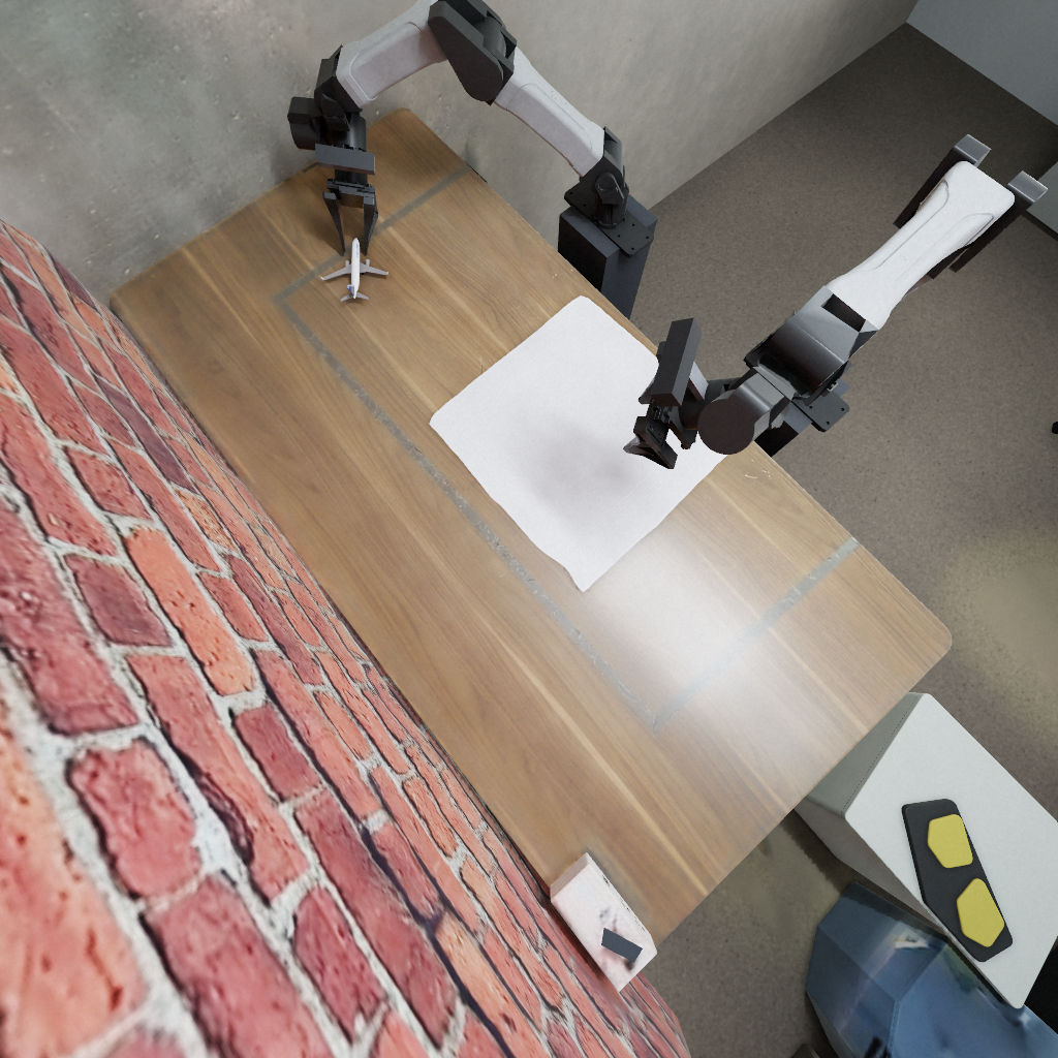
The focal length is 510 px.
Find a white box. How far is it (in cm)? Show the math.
Pixel: (878, 785)
Endpoints: (908, 906), (1023, 789)
Apparent size = sqrt((1023 - 908)^2 + (906 - 789)^2) = 164 px
Actual size: about 37.9 cm
Distance from the camera = focal length * actual size / apparent size = 510 * 37.9 / 164 = 117.9 cm
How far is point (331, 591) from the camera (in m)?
0.845
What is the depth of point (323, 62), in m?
0.807
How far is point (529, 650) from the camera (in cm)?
81.8
